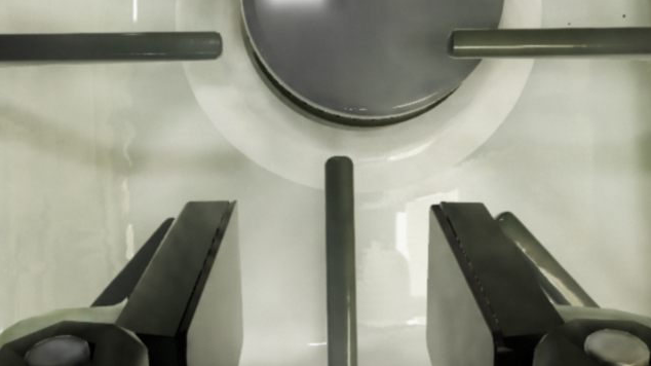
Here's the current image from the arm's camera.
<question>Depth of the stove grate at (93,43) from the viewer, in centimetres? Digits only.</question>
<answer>15.9</answer>
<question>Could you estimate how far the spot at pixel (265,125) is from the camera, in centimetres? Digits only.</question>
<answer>20.6</answer>
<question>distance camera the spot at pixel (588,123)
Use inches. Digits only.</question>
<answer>8.4</answer>
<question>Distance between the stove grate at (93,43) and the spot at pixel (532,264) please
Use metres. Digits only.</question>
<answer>0.103</answer>
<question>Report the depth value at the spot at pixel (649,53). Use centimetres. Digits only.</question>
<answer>16.3</answer>
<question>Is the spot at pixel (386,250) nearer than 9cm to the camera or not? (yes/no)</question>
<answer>no</answer>
